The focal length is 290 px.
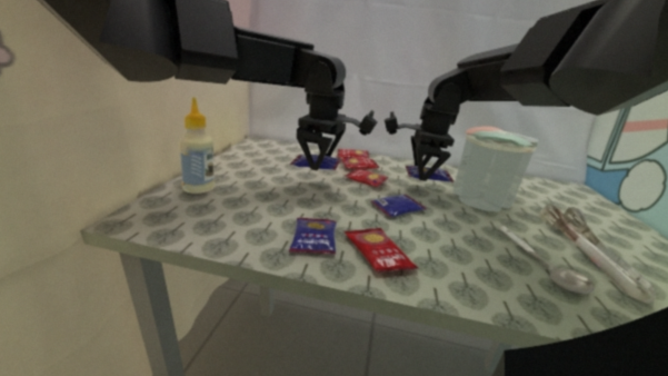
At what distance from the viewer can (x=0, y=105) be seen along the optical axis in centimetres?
33.3

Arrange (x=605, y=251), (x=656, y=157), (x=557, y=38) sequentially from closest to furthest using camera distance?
(x=557, y=38)
(x=605, y=251)
(x=656, y=157)

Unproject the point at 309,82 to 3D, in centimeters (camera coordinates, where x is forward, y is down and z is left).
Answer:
(52.0, -18.7, 4.3)

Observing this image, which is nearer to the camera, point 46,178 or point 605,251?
point 46,178

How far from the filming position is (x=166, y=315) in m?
0.582

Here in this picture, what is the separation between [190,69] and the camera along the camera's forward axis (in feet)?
1.393

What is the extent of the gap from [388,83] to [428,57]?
0.126m

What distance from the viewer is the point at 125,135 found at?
505 mm

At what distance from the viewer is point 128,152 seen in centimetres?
51.8

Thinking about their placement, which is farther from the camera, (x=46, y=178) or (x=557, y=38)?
(x=46, y=178)

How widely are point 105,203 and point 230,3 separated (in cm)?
53.8

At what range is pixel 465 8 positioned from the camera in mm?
752

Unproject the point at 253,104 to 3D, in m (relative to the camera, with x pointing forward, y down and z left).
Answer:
(0.958, -0.274, 0.261)

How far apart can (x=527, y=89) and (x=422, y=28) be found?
483 millimetres

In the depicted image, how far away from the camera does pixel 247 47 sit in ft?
1.502

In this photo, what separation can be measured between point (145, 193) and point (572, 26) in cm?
72.1

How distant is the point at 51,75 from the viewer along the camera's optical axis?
0.385 meters

